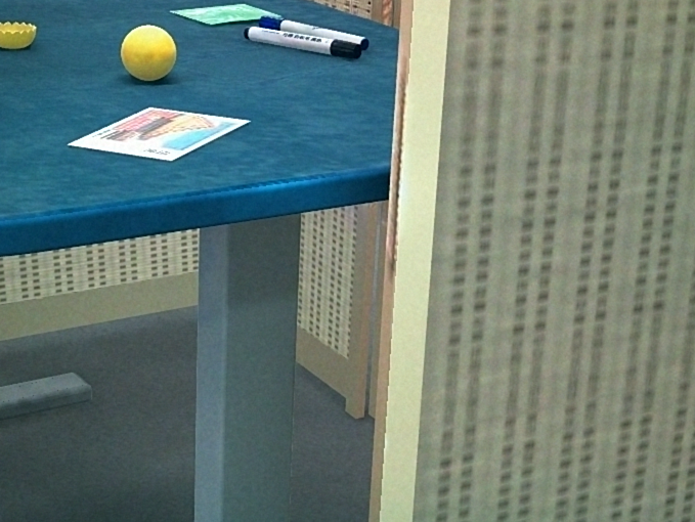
the white marker at [317, 46] distance to camera: 1.60 m
the yellow round shell at [26, 34] depth (from camera): 1.55 m
the yellow ball at [146, 53] / the green square packet at [240, 10] distance: 0.37 m
the rectangular picture card at [191, 131] range from camera: 1.28 m
sensor-to-yellow ball at [146, 53] distance: 1.42 m
the green square packet at [240, 10] depth estimate: 1.77 m
the spot at [430, 401] depth from viewpoint: 1.25 m
